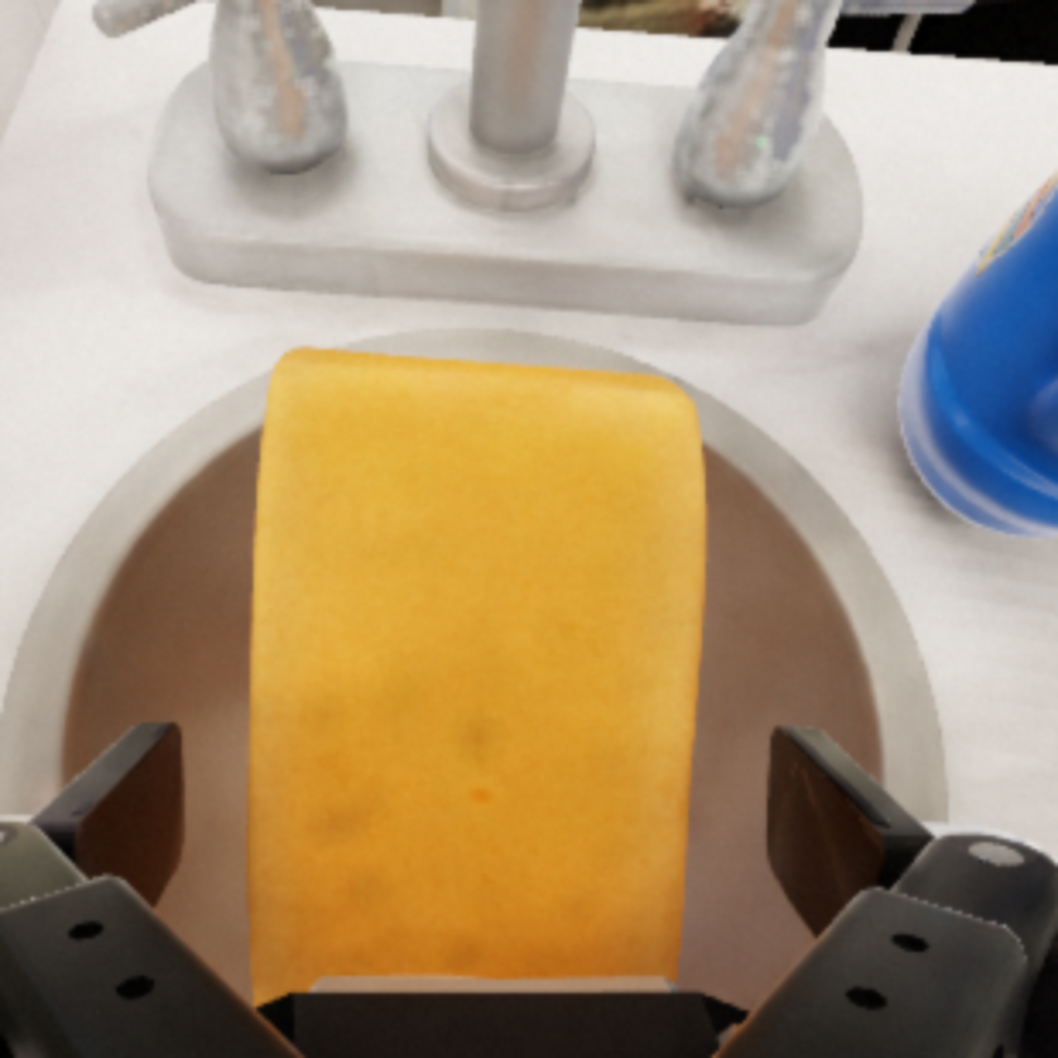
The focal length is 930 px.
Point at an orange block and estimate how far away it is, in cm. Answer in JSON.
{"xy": [463, 768], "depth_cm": 11.5}
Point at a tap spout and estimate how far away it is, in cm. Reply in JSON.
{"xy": [535, 5], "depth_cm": 16.6}
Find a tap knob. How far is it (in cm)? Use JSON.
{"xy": [272, 94], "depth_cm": 18.2}
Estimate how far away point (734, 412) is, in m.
0.194
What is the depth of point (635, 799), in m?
0.114
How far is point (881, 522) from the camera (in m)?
0.187
